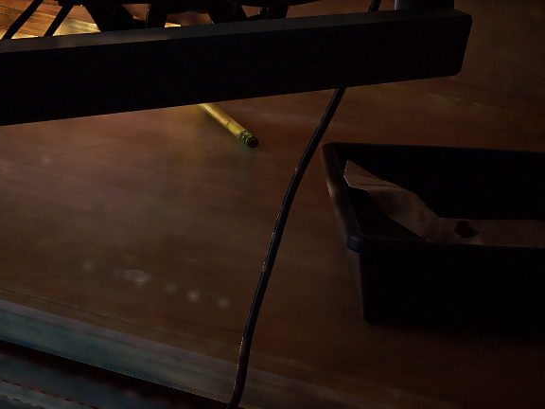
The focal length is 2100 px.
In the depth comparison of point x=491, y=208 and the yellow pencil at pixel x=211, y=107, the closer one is point x=491, y=208.
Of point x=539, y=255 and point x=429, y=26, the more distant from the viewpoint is point x=539, y=255.
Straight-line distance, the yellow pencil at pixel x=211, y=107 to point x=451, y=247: 39.6 centimeters.
